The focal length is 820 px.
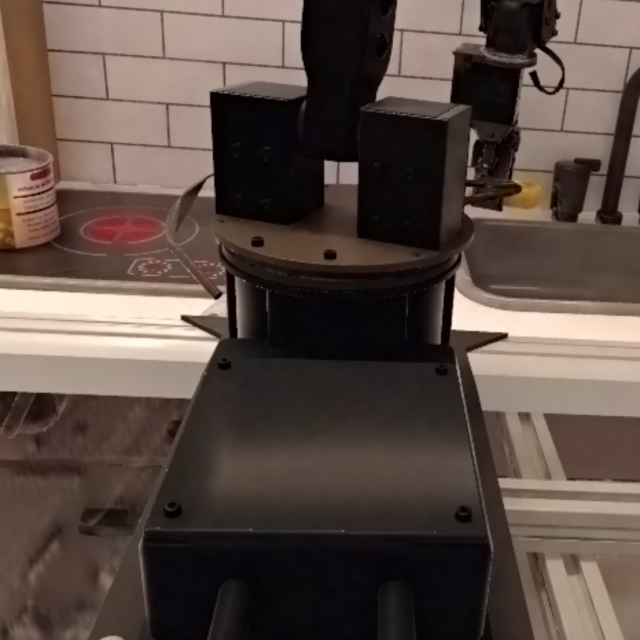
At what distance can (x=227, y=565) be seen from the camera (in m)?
0.208

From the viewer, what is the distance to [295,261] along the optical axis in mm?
282

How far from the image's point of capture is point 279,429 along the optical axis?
0.817ft

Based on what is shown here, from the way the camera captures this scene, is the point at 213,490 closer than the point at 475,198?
Yes

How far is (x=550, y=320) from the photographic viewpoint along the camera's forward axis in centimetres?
53.0

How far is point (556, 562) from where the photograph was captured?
0.966 ft

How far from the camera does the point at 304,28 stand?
0.291 metres

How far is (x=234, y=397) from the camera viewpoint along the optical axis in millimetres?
266

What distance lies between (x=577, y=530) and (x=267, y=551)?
0.146 m

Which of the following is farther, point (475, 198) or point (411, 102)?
point (475, 198)

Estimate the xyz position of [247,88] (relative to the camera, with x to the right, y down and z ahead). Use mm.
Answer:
(-26, -86, 314)

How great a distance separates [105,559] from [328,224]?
37.7 cm

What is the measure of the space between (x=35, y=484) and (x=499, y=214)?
429 mm

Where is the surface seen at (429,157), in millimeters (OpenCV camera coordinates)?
(38, -56, 280)

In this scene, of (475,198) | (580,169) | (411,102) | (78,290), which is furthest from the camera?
(580,169)

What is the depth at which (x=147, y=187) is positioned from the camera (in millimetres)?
753

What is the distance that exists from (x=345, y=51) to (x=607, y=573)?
455 millimetres
